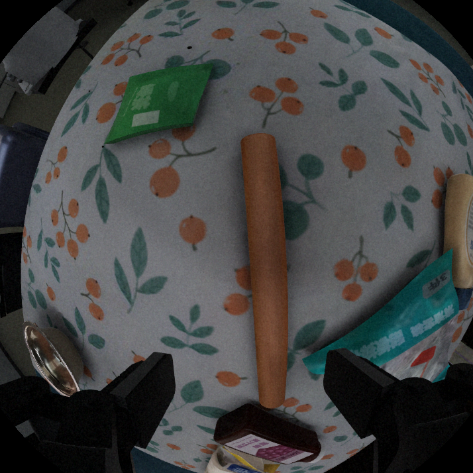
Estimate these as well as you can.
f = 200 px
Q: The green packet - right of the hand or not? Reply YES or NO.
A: NO.
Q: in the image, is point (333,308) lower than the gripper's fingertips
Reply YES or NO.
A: NO.
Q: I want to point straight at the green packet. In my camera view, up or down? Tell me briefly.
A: Up from the camera's view.
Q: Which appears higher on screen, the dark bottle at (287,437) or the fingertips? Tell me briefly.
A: The fingertips are higher in the shot.
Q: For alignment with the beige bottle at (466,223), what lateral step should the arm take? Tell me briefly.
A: Approximately 22 cm to the right.
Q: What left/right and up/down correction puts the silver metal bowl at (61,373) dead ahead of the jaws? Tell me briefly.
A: That's 29 cm to the left and 15 cm down.
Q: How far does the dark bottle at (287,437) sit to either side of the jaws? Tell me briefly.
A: Probably 5 cm to the right.
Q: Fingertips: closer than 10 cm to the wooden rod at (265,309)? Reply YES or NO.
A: YES.
